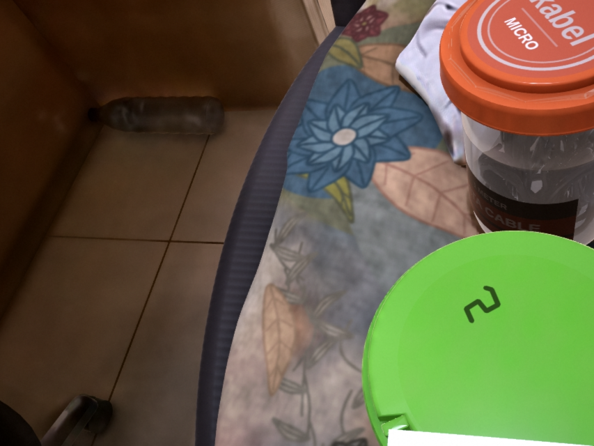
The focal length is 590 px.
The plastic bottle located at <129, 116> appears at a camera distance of 127.8 centimetres.
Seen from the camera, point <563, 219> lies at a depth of 34.2 centimetres.
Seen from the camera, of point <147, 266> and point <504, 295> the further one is point <147, 266>.
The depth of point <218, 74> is 119.4 centimetres.
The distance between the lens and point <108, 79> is 129.6 centimetres.
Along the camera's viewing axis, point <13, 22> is 116.4 centimetres out.
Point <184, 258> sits 110.6 centimetres from the camera.
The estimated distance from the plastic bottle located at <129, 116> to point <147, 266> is 35.5 centimetres.
